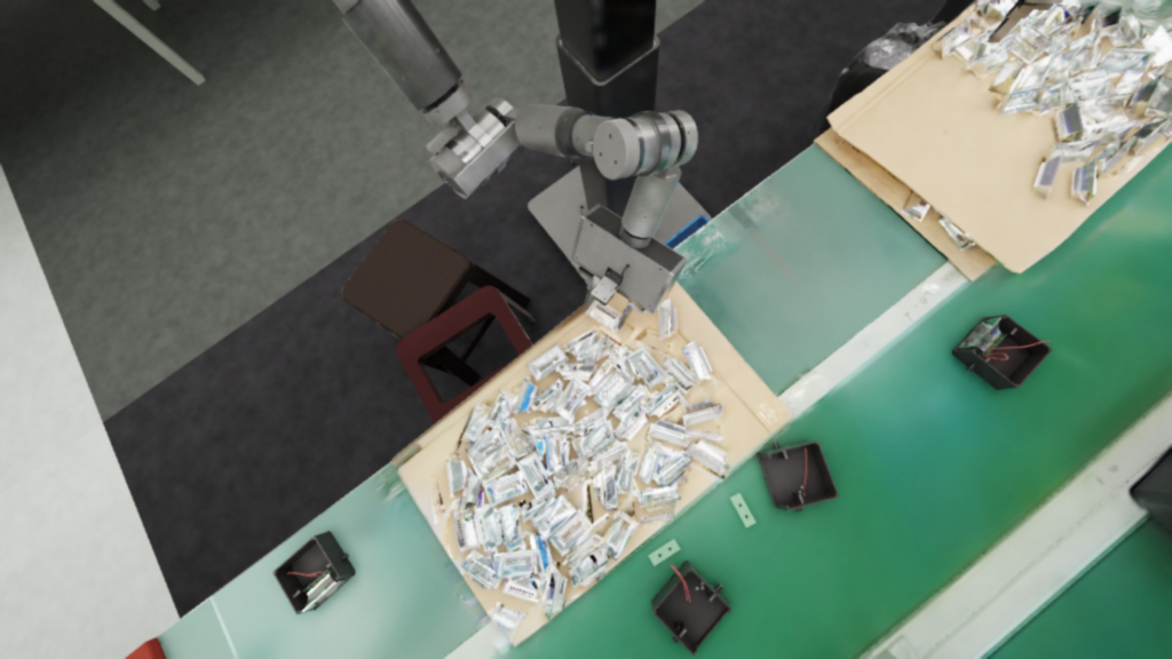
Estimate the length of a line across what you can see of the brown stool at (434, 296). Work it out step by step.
True size ≈ 25.2 cm
Opposite edges: (410, 333), (463, 254)
Size in the image = √((463 - 410)² + (333 - 254)²) = 95 px
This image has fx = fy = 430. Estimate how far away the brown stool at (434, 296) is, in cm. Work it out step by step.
Distance = focal length · true size / size in the image = 430 · 25.2 / 95 = 114.1 cm
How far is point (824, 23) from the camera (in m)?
1.70
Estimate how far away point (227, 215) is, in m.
1.76
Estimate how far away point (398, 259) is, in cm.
118.0
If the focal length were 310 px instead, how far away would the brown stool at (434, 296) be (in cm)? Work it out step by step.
Distance = focal length · true size / size in the image = 310 · 25.2 / 95 = 82.2 cm
